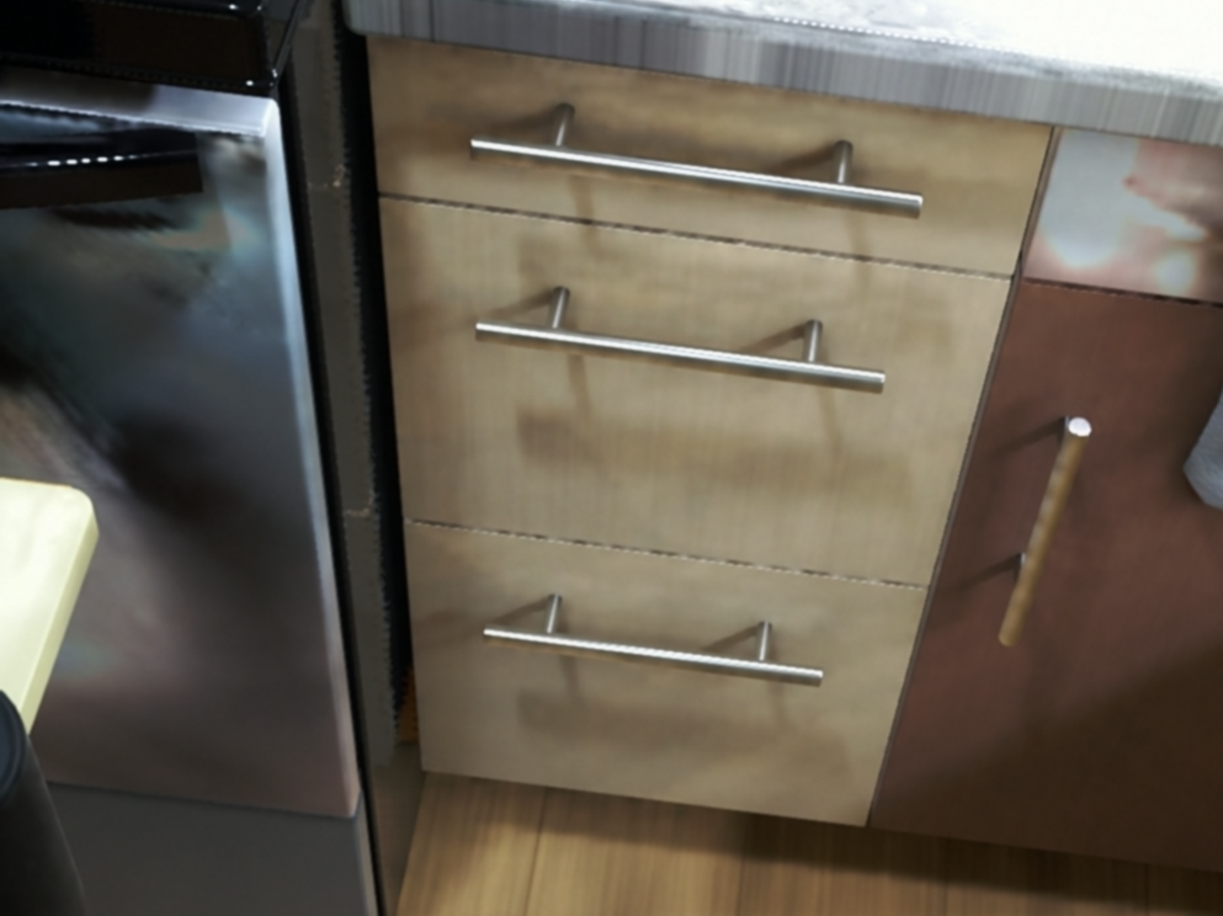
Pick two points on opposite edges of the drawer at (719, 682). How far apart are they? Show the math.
Actual size ≈ 30.8 cm
Opposite edges: (412, 643), (896, 706)
Apparent size = √((896 - 412)² + (706 - 643)²) = 488 px
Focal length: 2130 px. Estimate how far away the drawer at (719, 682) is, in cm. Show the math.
Depth = focal length · actual size / apparent size = 2130 · 30.8 / 488 = 134.4 cm
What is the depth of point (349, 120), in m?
0.988
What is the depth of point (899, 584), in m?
1.247
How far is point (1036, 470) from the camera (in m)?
1.149
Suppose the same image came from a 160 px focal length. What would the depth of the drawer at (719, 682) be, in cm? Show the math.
Depth = focal length · actual size / apparent size = 160 · 30.8 / 488 = 10.1 cm
